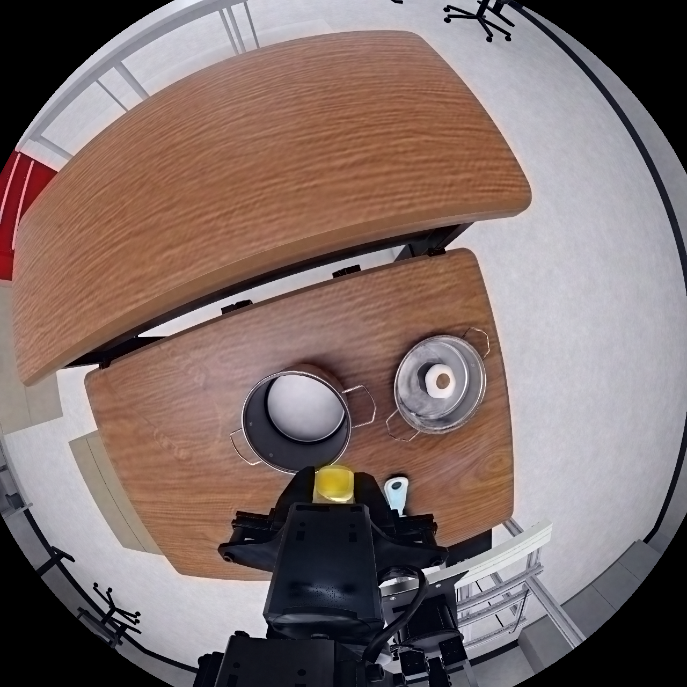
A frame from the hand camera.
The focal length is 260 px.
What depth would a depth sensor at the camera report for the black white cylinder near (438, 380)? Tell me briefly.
Approximately 0.240 m.
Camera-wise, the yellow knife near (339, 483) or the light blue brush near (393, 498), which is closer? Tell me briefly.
The yellow knife.
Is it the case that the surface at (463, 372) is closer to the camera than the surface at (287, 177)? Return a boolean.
False
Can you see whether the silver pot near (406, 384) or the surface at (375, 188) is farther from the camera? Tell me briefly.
Farther: the silver pot near (406, 384)
